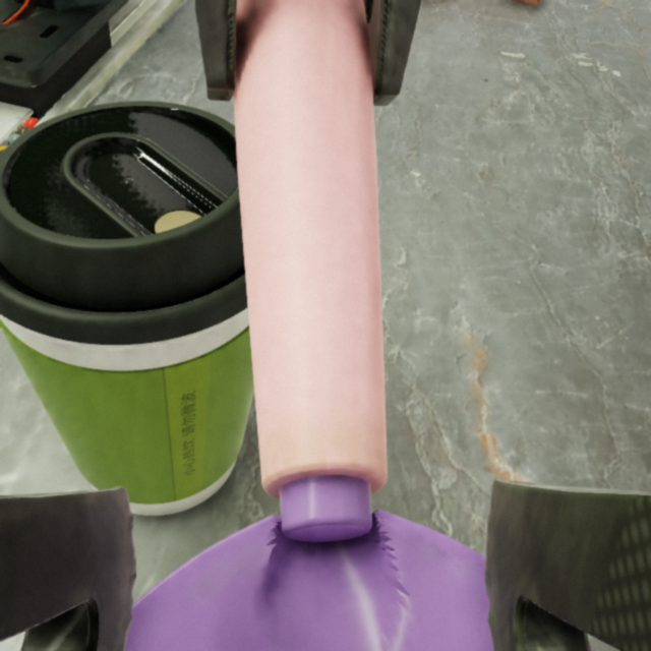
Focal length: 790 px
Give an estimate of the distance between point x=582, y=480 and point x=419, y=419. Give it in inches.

Approximately 2.6 inches

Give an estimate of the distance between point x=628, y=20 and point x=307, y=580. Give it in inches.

Approximately 23.0 inches

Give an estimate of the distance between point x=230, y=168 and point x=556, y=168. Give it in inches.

Approximately 11.1 inches

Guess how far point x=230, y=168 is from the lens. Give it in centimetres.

Approximately 21.5 centimetres

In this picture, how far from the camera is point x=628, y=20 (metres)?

Approximately 0.579 metres

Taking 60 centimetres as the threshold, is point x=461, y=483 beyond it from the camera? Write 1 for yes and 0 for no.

0

